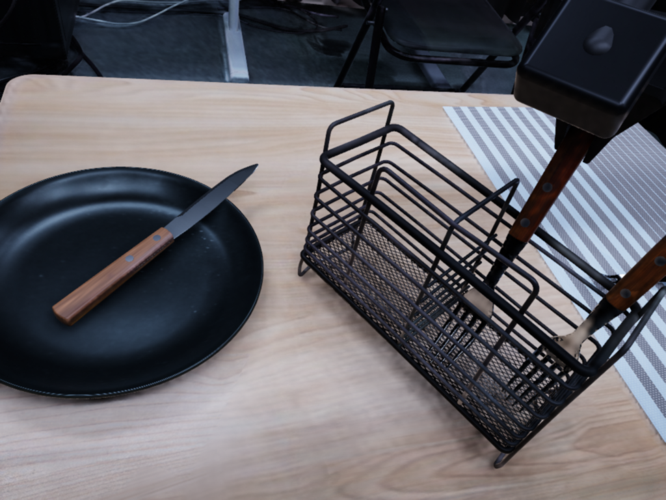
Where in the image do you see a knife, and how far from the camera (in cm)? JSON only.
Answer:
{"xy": [127, 263], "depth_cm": 37.4}

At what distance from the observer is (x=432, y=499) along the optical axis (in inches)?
12.75

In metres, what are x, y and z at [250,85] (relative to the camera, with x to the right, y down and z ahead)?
(-0.100, -0.197, 0.615)

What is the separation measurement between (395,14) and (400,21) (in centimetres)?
3.1

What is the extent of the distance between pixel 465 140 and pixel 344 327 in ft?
1.06

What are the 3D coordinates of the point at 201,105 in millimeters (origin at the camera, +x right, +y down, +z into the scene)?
(-146, -160, 569)

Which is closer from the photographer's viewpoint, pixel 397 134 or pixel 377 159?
pixel 377 159

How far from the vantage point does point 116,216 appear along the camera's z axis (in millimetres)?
425

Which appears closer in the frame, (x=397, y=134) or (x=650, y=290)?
(x=650, y=290)

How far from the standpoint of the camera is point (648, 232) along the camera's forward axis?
0.56 m

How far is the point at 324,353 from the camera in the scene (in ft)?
1.25

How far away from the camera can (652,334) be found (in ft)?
1.49

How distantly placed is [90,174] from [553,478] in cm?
42.2

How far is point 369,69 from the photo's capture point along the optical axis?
4.049 ft

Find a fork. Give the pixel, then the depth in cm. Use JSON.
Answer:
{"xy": [510, 250], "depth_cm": 32.8}

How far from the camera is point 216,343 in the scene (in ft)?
1.12

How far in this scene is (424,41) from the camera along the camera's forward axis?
118.8 cm

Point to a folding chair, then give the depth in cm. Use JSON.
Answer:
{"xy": [413, 28], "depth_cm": 121.4}

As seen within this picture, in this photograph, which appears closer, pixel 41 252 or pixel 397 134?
pixel 41 252

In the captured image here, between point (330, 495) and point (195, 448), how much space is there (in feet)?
0.29

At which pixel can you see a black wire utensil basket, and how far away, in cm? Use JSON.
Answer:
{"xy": [579, 385], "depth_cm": 26.3}
